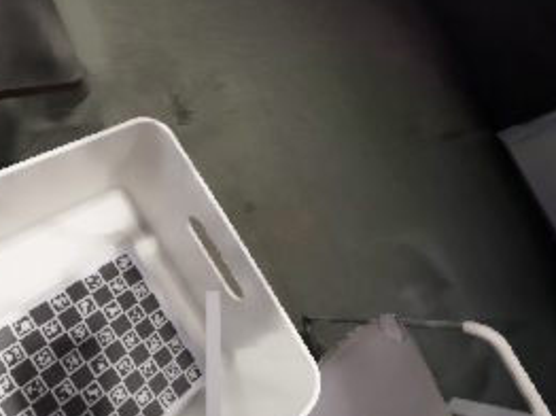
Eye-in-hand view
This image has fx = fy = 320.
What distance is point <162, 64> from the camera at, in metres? 1.341 m.
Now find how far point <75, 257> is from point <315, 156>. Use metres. 1.495 m.
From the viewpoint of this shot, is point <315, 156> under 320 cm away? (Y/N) Y.
